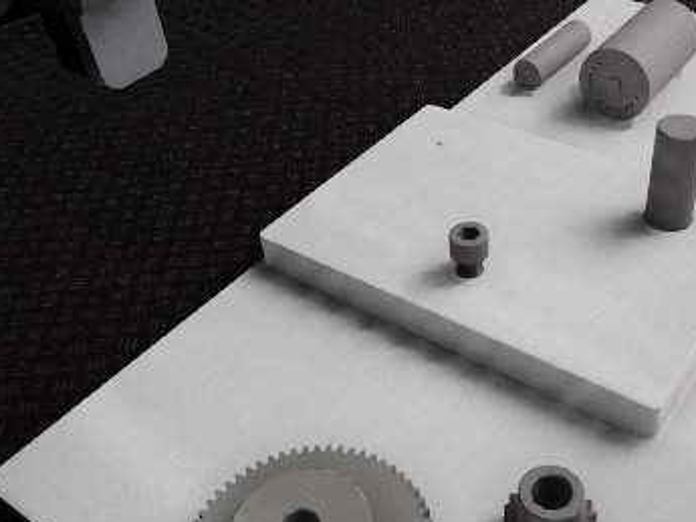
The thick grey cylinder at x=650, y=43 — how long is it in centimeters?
around 6.4 cm

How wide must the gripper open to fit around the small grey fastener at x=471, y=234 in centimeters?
around 1.2 cm

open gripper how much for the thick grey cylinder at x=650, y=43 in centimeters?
around 3.2 cm

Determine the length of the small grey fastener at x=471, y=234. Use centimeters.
around 1.8 cm

